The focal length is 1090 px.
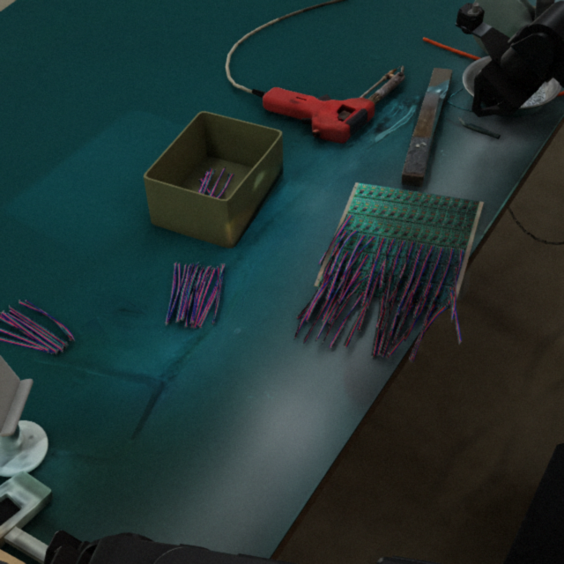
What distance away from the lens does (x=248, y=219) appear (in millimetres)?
1352

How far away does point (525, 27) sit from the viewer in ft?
4.319

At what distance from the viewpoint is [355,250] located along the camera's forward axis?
1299 mm

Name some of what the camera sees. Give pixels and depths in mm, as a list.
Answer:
- green circuit board (421,236): 1329 mm
- olive-green open box (228,144): 1431 mm
- long rectangular bar (420,157): 1414 mm

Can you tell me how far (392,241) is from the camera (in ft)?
4.333

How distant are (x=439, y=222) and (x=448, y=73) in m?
0.306

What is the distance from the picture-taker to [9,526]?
1.043 meters

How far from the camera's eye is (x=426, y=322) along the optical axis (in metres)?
1.220

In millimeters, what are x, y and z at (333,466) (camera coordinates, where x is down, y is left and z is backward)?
(189, -53, -1112)

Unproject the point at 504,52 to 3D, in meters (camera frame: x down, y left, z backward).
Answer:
(-0.287, -0.279, -1.358)

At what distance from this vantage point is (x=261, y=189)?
136.1 centimetres

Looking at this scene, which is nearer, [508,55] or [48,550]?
[48,550]

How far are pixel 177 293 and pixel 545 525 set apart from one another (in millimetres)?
716

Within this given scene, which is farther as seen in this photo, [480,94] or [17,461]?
[480,94]

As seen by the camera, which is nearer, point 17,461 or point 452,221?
point 17,461

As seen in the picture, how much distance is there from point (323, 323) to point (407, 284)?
0.388ft

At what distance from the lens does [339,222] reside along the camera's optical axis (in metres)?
1.356

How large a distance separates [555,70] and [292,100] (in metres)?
0.380
